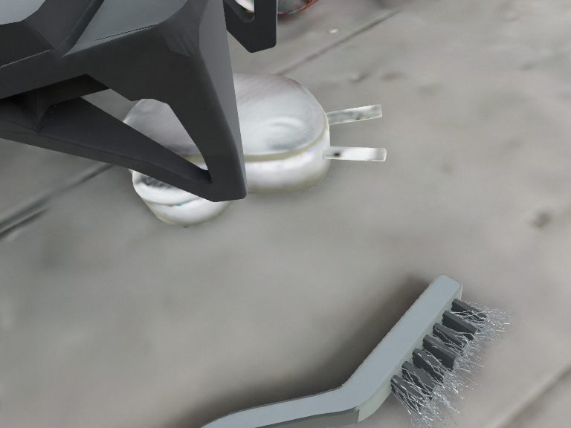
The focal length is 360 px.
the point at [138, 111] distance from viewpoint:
15.7 cm
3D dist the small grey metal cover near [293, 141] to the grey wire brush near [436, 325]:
7.9 cm
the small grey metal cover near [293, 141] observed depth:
13.6 cm
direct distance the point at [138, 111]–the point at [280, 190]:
7.1 cm
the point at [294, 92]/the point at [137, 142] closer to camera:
the point at [137, 142]
